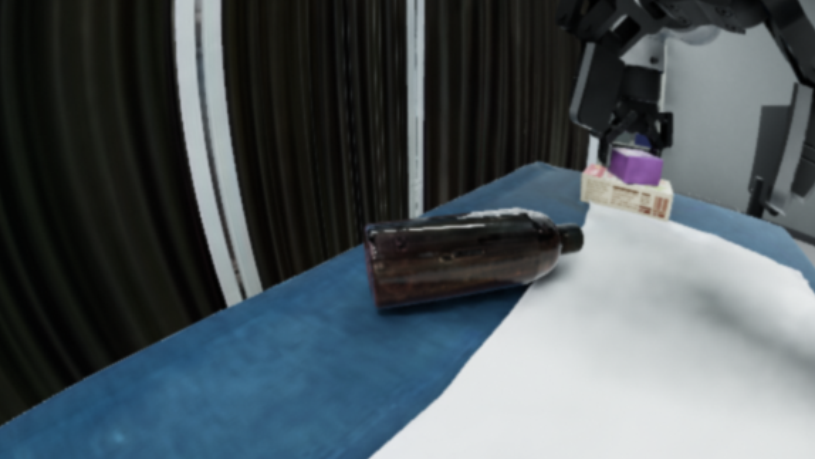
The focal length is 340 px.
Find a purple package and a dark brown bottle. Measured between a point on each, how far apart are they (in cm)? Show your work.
Purple package: pixel (622, 159), depth ~ 44.1 cm
Dark brown bottle: pixel (428, 265), depth ~ 23.4 cm
Offset across the image ~ 33.6 cm
Depth offset = 44.1 - 23.4 = 20.7 cm
Straight-line distance = sqrt(offset across the image**2 + depth offset**2) = sqrt(33.6**2 + 20.7**2) = 39.5 cm
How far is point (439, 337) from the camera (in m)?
0.23
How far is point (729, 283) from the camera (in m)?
0.25
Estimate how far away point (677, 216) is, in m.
0.44
